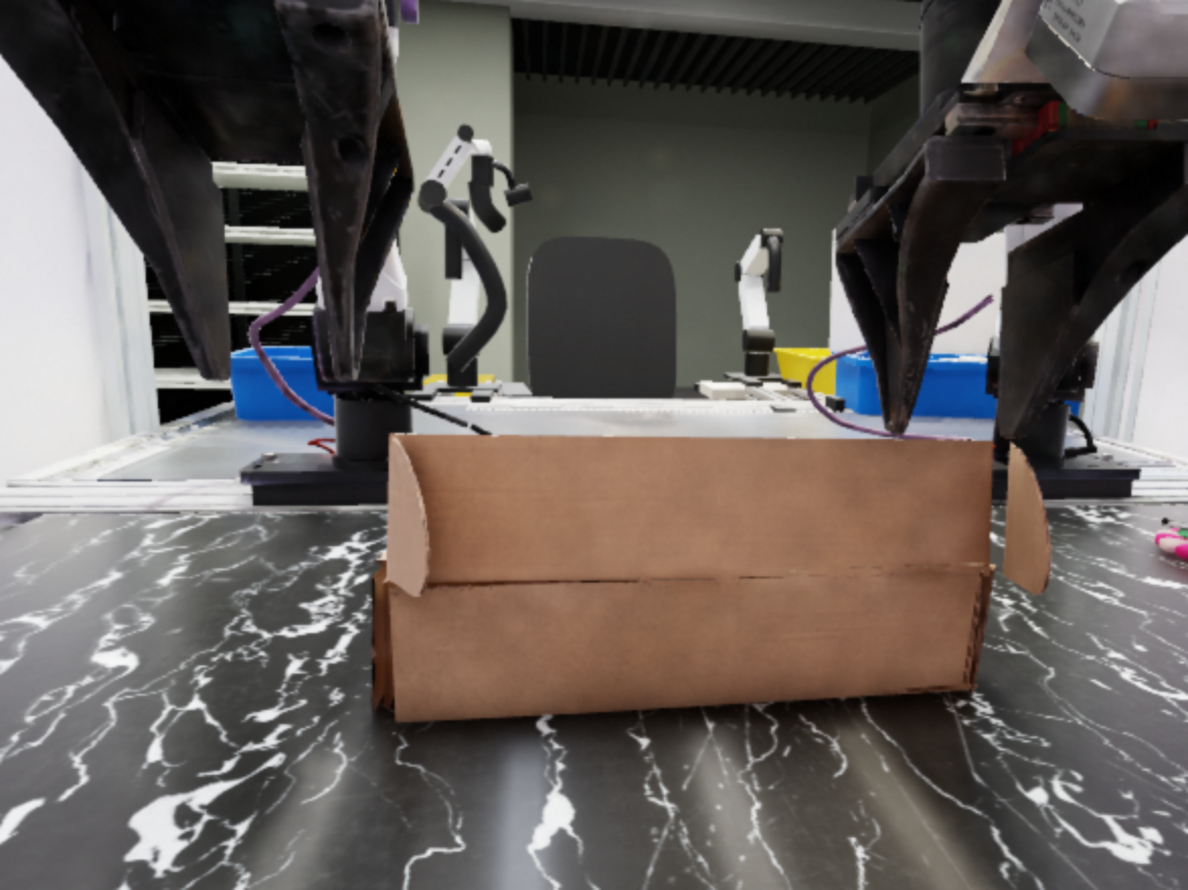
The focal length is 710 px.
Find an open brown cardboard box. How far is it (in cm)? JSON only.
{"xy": [699, 524], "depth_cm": 29.8}
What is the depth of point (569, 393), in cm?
212.5
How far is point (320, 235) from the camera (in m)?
0.207
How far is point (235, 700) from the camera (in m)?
0.305
